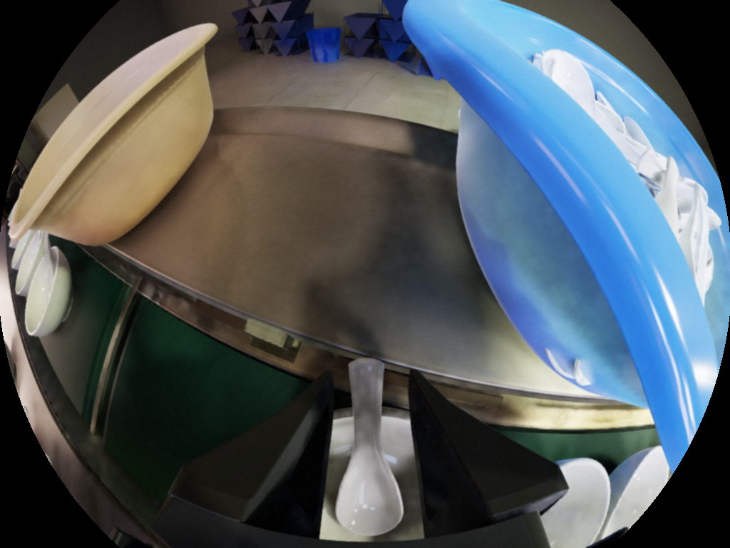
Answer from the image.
If you stretched a string from the white spoon near x=376, y=502 straight to the beige plastic basin near x=120, y=123, how long would it be? I need it in centimetres.
27.1 cm
If you stretched a string from the surface at x=145, y=96 straight to the surface at x=396, y=295, how long would it be? I need it in centimetres.
19.9 cm
If you stretched a string from the surface at x=190, y=307 straight to the surface at x=537, y=145, how long would it be? I need it in centimetres.
22.3 cm
If you stretched a string from the surface at x=292, y=202 straight to the surface at x=348, y=231, how long would it be? I need it in centimetres.
4.7 cm
depth check: the white spoon near x=376, y=502 beyond the surface at x=292, y=202? True or false?
false
closer one? the surface at x=368, y=155 / the surface at x=145, y=96
the surface at x=145, y=96
